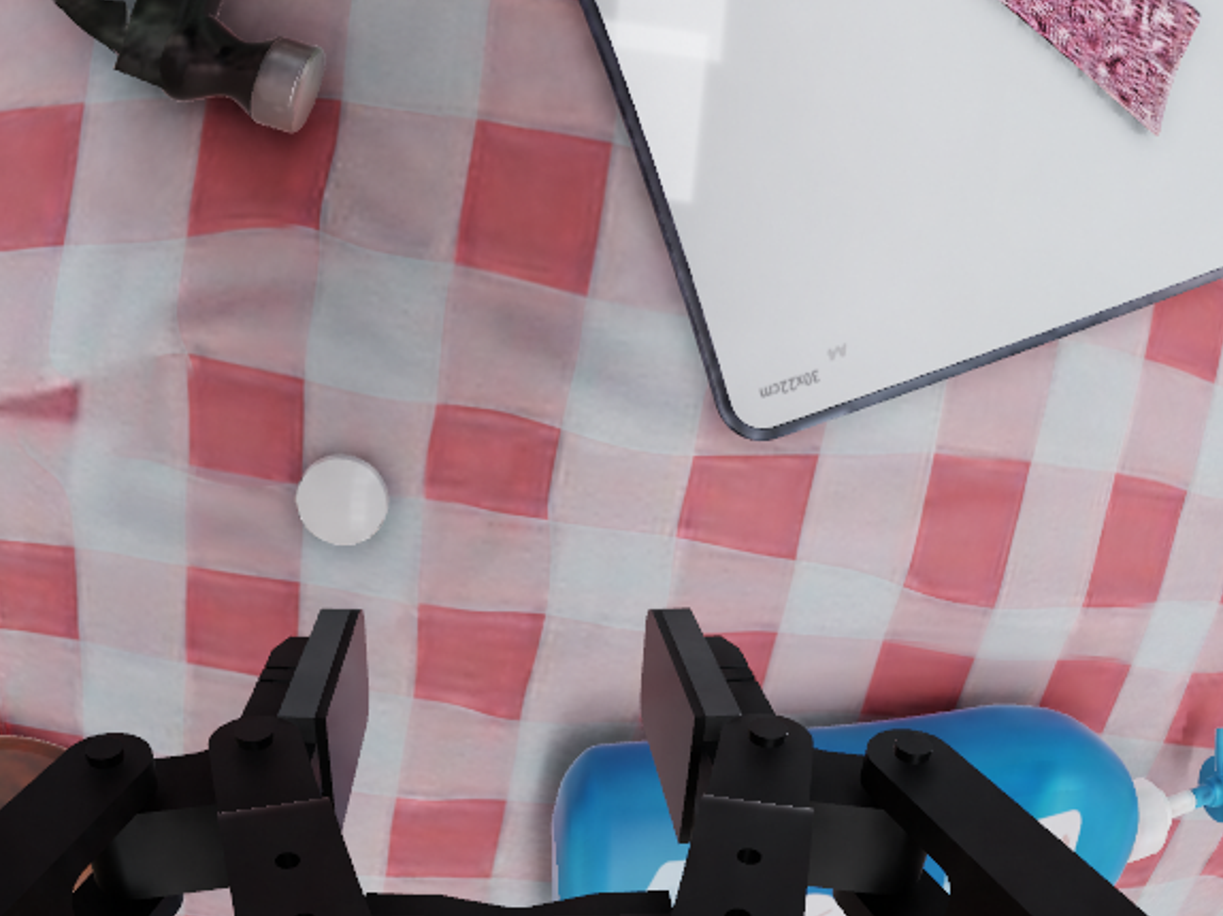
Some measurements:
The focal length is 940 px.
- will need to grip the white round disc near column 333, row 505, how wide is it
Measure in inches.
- Best guess: 1.2 inches.
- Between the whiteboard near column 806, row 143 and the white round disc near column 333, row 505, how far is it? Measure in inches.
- Looks like 7.3 inches.
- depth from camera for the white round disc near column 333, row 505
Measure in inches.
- About 11.5 inches.
